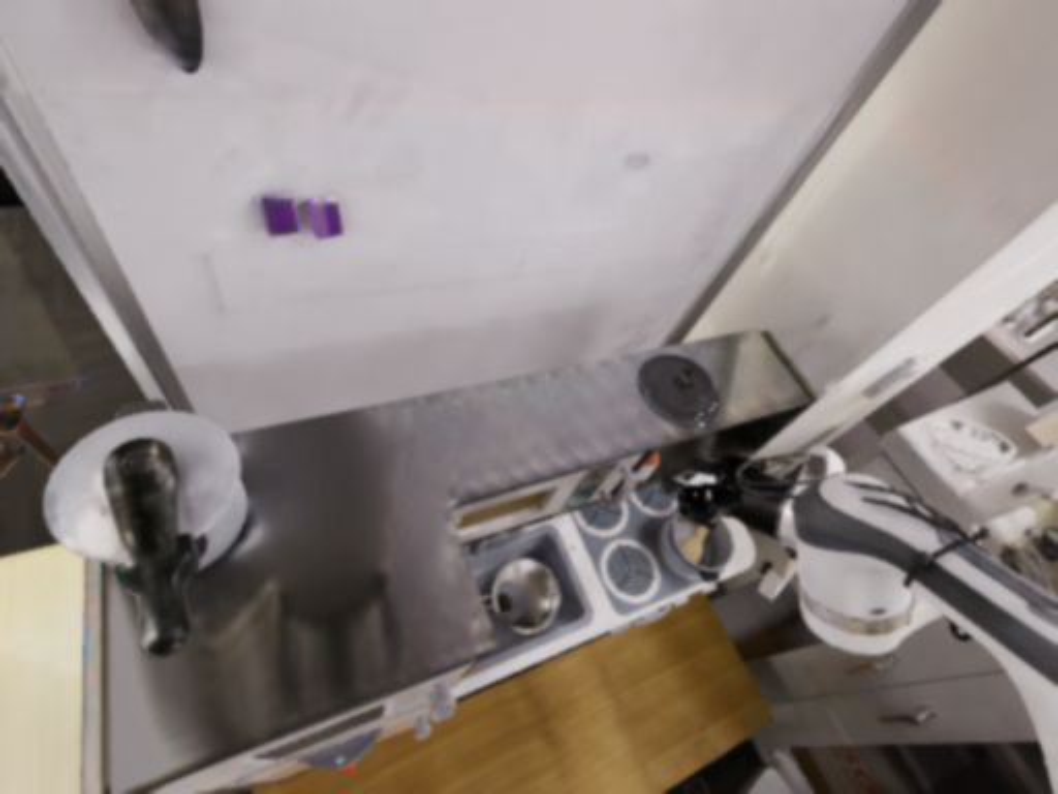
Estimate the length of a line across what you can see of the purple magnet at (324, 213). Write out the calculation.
Real size ≈ 5.0 cm
Edges: (321, 196), (329, 237)
Apparent size = √((329 - 321)² + (237 - 196)²) = 42 px
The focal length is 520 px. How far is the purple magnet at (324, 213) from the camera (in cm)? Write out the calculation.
Depth = focal length × real size / apparent size = 520 × 5.0 / 42 = 61.9 cm
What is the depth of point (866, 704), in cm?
125.0
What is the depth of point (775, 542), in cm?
138.7
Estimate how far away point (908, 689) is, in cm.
114.7
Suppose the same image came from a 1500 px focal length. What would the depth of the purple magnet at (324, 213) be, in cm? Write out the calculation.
Depth = focal length × real size / apparent size = 1500 × 5.0 / 42 = 178.6 cm
